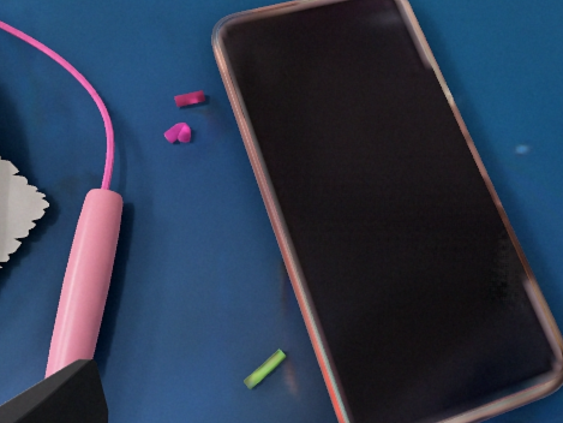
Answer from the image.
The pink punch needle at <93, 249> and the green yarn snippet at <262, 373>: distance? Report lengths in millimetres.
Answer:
65
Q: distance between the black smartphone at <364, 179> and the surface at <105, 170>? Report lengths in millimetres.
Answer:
87
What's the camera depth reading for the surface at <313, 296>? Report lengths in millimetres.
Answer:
212
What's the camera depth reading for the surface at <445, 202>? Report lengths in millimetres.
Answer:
225
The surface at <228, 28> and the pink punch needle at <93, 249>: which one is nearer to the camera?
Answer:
pink punch needle at <93, 249>
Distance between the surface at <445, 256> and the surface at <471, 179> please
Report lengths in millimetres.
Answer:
31
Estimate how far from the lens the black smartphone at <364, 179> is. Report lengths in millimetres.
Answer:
227
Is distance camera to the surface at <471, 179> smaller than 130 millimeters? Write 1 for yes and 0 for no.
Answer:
0
